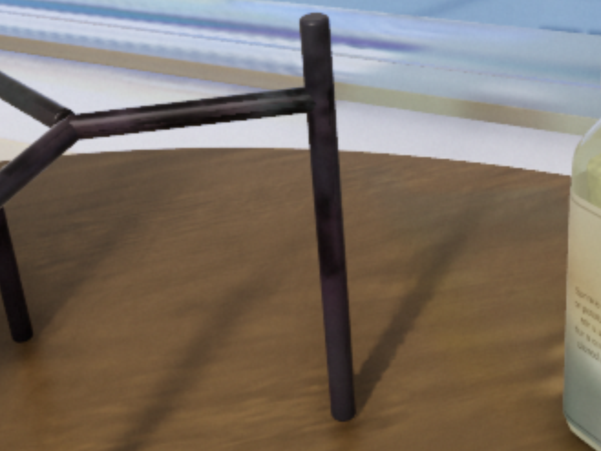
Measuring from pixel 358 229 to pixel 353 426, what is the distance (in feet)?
0.311

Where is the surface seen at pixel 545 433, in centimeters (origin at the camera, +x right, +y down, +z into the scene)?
(6.2, 5.2, 28.4)

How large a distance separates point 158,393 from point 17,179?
0.334 ft

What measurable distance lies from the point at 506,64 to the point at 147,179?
0.545 meters

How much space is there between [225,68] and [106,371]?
2.127ft

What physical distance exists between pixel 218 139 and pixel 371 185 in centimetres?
47.7

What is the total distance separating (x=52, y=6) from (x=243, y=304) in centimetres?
83.9

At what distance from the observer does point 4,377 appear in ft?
1.046

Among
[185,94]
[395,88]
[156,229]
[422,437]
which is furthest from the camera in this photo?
[185,94]

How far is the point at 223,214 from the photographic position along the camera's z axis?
1.265 ft

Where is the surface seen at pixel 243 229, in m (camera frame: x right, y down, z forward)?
(-0.019, 0.001, 0.377)

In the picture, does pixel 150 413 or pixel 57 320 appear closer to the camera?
pixel 150 413

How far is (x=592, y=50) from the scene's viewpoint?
90.4 cm

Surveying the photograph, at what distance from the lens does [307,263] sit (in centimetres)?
35.6

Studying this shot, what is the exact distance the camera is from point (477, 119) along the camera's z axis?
0.851 metres

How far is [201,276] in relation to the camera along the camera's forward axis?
354 mm

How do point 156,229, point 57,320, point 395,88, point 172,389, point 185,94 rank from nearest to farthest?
point 172,389, point 57,320, point 156,229, point 395,88, point 185,94

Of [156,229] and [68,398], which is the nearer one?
[68,398]

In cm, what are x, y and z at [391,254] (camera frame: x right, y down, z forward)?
(2.9, 0.9, 35.7)

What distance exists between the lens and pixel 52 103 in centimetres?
24.7

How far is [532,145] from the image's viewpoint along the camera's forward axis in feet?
2.660

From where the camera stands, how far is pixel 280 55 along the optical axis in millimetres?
950

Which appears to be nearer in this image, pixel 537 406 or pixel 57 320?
pixel 537 406
